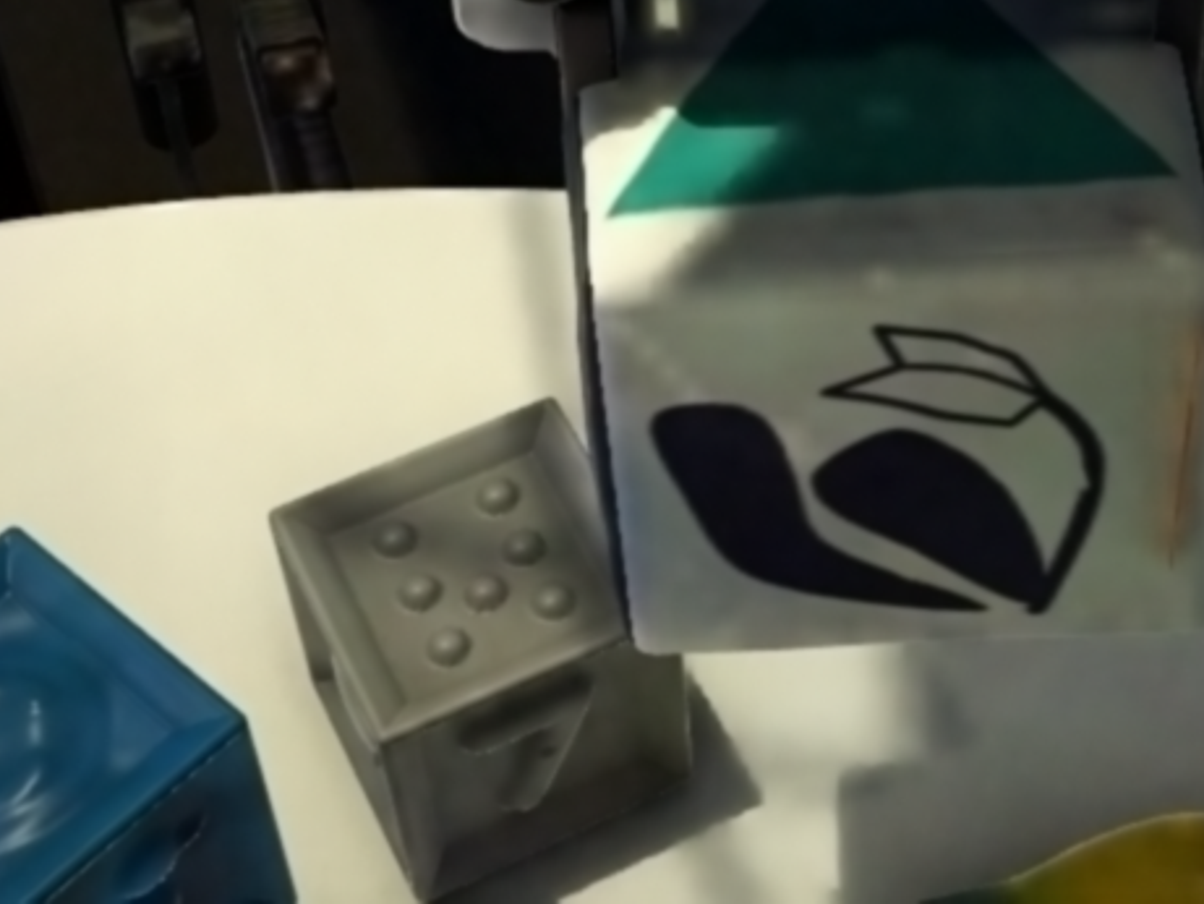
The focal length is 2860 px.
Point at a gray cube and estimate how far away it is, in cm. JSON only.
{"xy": [474, 743], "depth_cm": 48.6}
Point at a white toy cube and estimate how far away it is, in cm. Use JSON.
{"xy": [894, 338], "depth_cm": 34.4}
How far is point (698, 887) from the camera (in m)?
0.511
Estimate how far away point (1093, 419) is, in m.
0.355
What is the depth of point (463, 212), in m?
0.623
